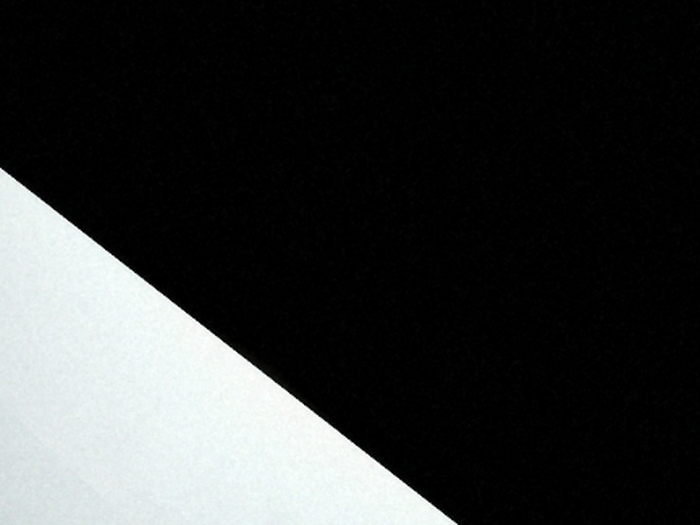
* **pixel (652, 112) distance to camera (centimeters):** 46.3
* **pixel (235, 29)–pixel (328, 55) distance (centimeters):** 9.0
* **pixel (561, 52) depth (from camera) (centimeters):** 47.7
